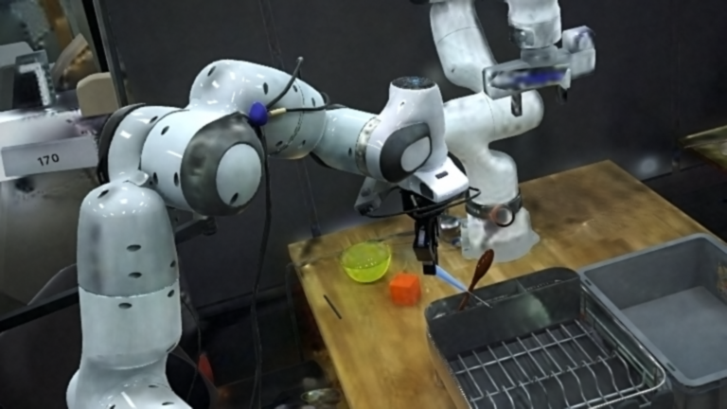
Check whether the distance from the camera to the yellow-green bowl located at (369, 257) exceeds 2.7 m. True or false? Answer: False
If I drew a straight line from the yellow-green bowl located at (369, 257) to the brown spoon located at (480, 268), how long would it be (m)? Answer: 0.49 m
Judging by depth only, is the cutlery caddy located at (479, 333) nearer to the viewer than the orange block located at (402, 291)? True or false? Answer: True
